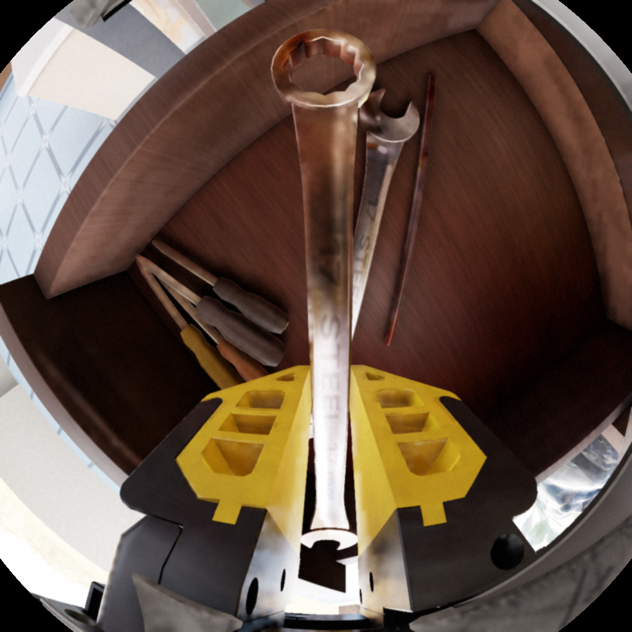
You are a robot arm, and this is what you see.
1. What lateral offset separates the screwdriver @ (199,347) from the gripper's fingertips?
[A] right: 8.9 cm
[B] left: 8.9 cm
B
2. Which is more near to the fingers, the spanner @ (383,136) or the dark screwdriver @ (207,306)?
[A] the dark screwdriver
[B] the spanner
A
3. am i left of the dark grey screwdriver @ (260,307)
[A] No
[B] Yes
A
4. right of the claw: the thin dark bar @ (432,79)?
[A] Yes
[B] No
A
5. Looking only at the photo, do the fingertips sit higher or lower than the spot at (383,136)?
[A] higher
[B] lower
B
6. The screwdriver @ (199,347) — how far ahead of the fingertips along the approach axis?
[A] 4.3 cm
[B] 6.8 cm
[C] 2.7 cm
B
